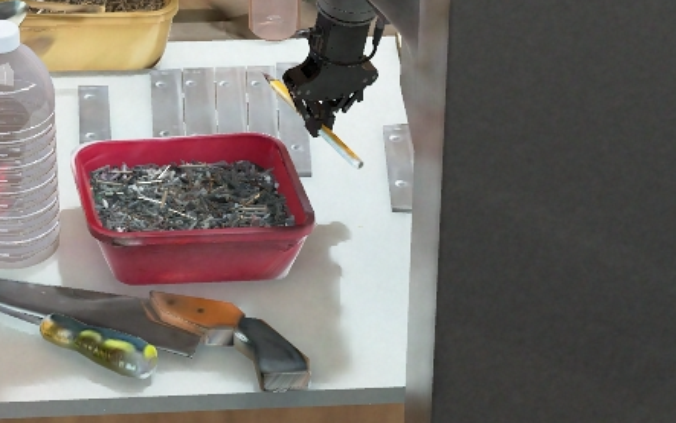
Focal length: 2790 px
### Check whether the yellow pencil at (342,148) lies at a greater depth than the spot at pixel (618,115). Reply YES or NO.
YES

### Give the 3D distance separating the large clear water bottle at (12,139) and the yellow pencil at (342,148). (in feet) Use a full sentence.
From the large clear water bottle at (12,139) to the yellow pencil at (342,148) it is 1.0 feet.

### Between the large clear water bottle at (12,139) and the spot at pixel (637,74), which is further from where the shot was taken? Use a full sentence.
For the spot at pixel (637,74) versus the large clear water bottle at (12,139), the deeper object is the large clear water bottle at (12,139).

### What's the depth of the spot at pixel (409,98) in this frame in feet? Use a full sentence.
The distance from the camera to the spot at pixel (409,98) is 7.4 feet.

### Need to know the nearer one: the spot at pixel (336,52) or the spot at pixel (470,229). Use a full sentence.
Looking at the spot at pixel (336,52) and the spot at pixel (470,229), the camera sits closer to the spot at pixel (470,229).

